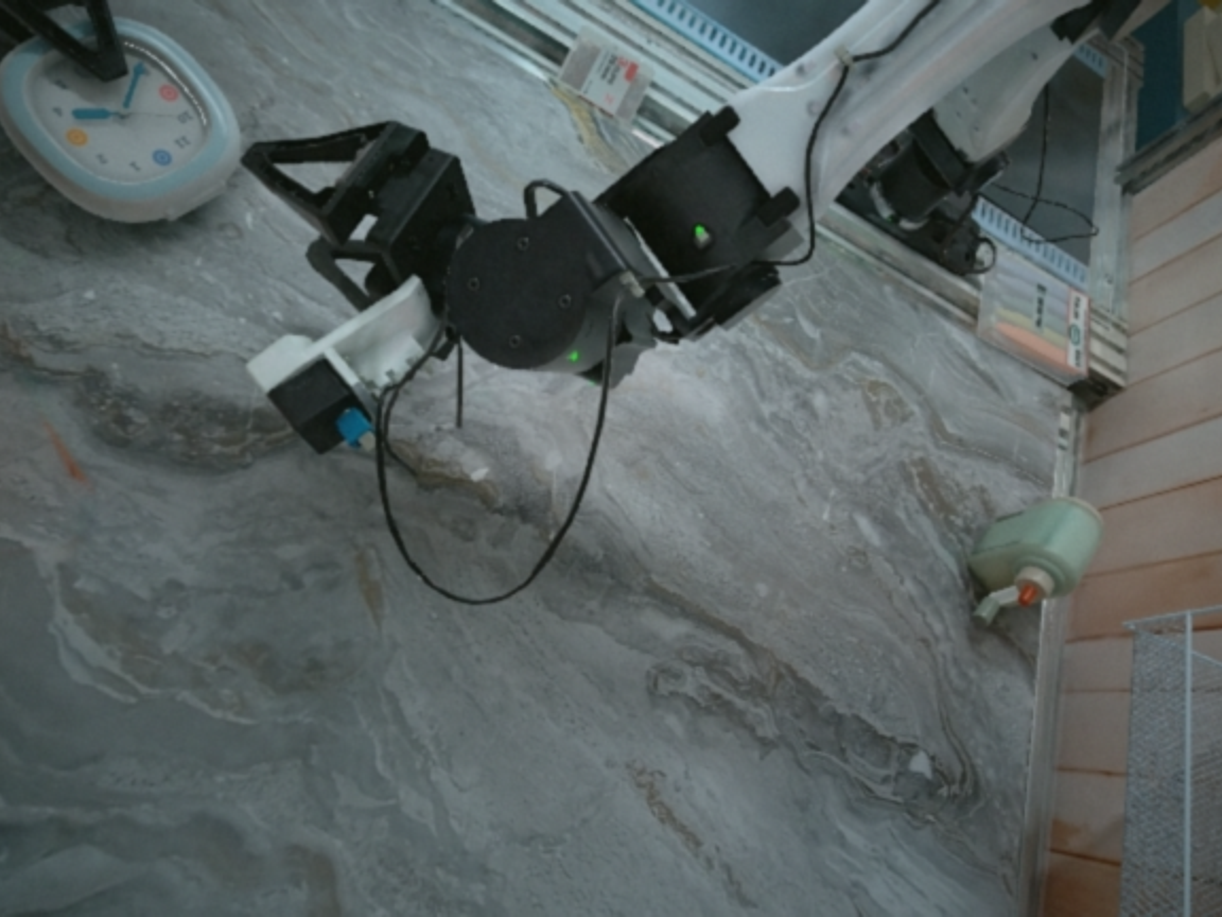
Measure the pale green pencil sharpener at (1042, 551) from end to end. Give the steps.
Real span ~ 10.5 cm
Opposite edges: (973, 577), (1102, 530)
Span in pixels = sqrt((1102 - 973)**2 + (577 - 530)**2) = 137 px
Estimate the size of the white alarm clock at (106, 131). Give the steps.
Real span ~ 10.5 cm
Opposite edges: (53, 185), (186, 52)
Span in pixels = sqrt((186 - 53)**2 + (185 - 52)**2) = 188 px
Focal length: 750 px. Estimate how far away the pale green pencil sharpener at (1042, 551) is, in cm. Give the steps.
Depth = focal length * real span / span in pixels = 750 * 10.5 / 137 = 57.5 cm
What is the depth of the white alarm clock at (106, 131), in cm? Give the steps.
Depth = focal length * real span / span in pixels = 750 * 10.5 / 188 = 41.9 cm
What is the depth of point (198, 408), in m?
0.437
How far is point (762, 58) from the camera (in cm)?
72.7
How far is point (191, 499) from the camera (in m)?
0.422
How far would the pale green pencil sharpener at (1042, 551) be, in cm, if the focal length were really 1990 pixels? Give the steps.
Depth = focal length * real span / span in pixels = 1990 * 10.5 / 137 = 152.5 cm
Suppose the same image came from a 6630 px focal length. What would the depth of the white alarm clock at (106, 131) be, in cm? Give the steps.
Depth = focal length * real span / span in pixels = 6630 * 10.5 / 188 = 370.3 cm
